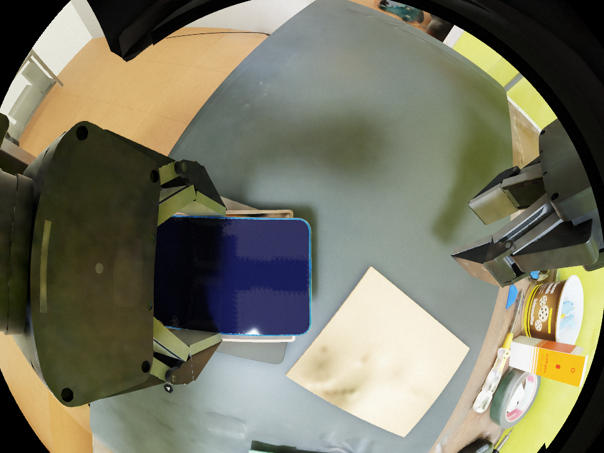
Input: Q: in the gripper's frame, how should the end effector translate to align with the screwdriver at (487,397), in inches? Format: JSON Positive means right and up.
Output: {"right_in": 11.0, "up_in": -6.5}
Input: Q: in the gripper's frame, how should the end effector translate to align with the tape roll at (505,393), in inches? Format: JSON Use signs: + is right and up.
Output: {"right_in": 12.6, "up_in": -6.9}
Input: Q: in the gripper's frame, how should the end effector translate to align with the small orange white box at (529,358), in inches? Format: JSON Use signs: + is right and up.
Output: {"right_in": 13.4, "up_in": -4.8}
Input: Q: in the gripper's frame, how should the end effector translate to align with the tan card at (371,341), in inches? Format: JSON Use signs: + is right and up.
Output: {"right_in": 4.6, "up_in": -2.4}
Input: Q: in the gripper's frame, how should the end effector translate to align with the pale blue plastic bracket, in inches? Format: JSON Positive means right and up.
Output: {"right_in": 17.0, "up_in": -2.7}
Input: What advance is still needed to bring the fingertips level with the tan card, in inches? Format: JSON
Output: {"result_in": 2.6}
